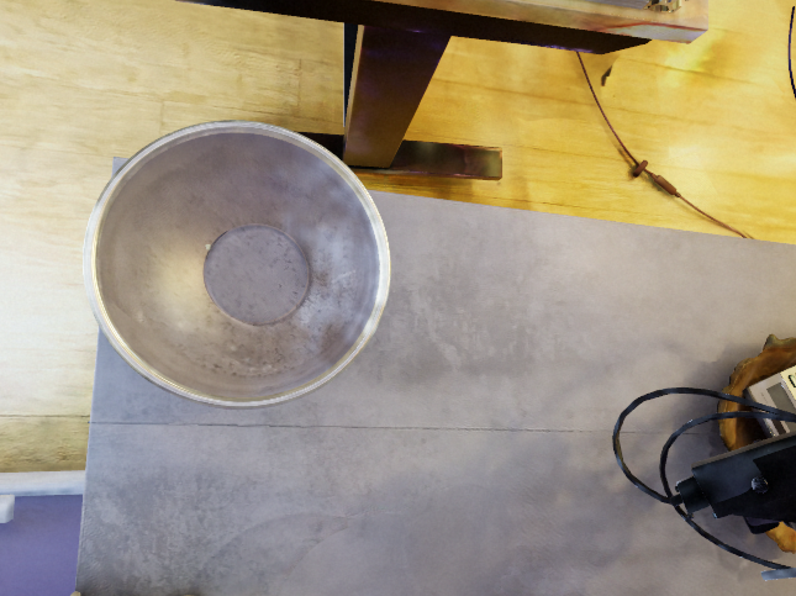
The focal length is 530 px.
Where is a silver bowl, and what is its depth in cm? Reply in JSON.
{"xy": [268, 278], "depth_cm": 43.8}
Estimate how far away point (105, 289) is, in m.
0.35
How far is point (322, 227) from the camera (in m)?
0.43
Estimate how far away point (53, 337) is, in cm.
108.4
